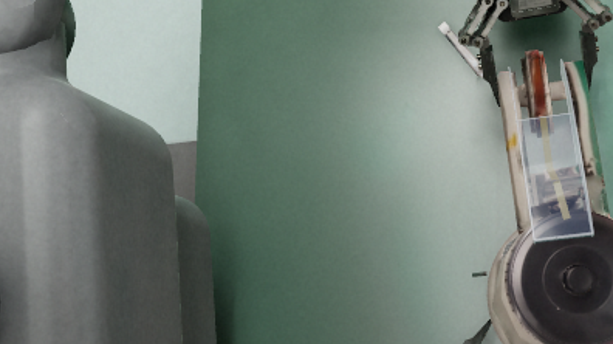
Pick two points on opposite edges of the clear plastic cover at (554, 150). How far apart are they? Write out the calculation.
Actual size: about 4.9 cm
Opposite edges: (521, 156), (580, 147)
Apparent size = sqrt((580 - 521)^2 + (156 - 147)^2) = 60 px
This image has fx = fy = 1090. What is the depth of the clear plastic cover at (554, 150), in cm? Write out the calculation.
Distance = focal length * actual size / apparent size = 1090 * 4.9 / 60 = 89.0 cm
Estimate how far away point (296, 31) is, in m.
1.20
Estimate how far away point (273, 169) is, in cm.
117.8
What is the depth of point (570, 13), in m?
1.14
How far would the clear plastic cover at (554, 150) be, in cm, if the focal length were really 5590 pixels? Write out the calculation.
Distance = focal length * actual size / apparent size = 5590 * 4.9 / 60 = 456.5 cm
